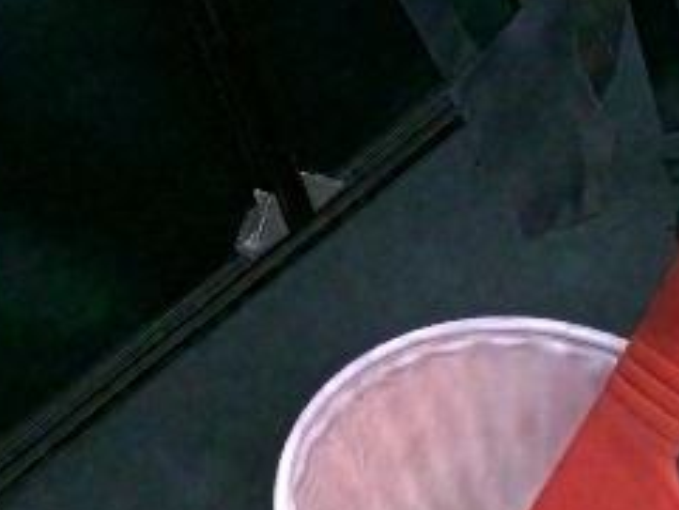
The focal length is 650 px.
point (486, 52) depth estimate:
0.134 m
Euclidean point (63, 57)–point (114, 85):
0.030 m
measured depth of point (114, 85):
0.323 m
